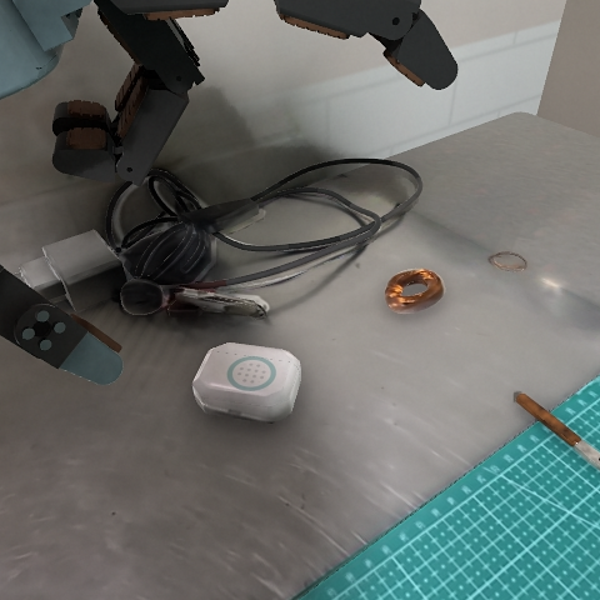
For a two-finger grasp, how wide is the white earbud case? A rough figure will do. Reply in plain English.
Around 2 in across.

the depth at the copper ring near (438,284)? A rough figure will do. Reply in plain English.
Depth: 14 in.

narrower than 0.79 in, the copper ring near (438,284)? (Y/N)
N.

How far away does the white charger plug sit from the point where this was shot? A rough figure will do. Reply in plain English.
Roughly 14 in.

